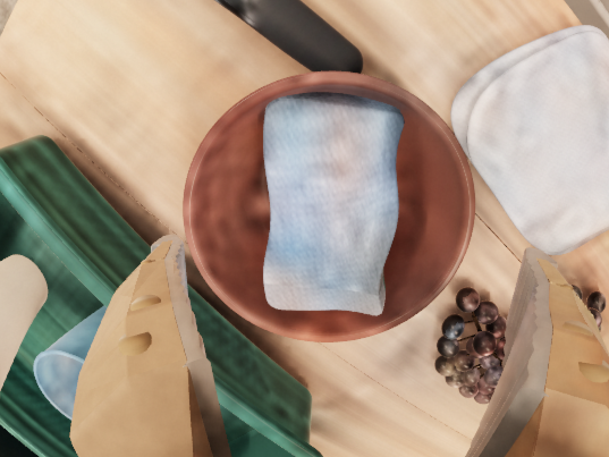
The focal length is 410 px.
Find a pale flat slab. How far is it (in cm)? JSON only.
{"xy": [572, 117], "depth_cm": 23.5}
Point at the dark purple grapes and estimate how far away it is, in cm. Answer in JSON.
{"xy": [461, 365], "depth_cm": 30.0}
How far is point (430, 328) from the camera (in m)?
0.306
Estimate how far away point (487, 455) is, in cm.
6.7
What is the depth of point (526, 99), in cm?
23.0
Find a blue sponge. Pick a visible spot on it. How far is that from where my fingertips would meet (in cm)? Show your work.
Where the fingertips would meet: pixel (355, 259), depth ~ 15.1 cm
Blue sponge: pixel (315, 228), depth ~ 20.8 cm
Forward = object depth - fingertip depth = 20.8 - 15.1 = 5.7 cm
Right of the fingertips ~ -1.8 cm
Down from the fingertips ~ -1.1 cm
Straight-line distance = sqrt(forward**2 + right**2 + down**2) = sqrt(5.7**2 + (-1.8)**2 + (-1.1)**2) = 6.1 cm
